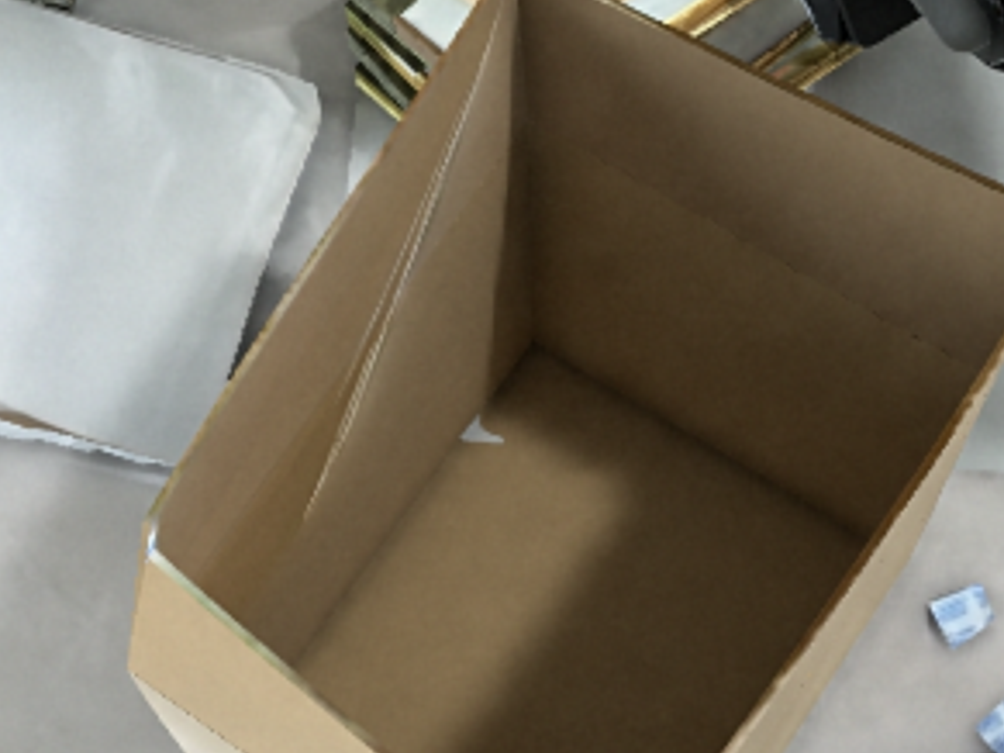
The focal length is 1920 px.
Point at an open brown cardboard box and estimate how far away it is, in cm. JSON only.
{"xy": [760, 371], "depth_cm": 86.4}
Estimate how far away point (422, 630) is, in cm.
94.7
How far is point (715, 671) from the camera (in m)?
0.921
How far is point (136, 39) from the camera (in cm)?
109.8
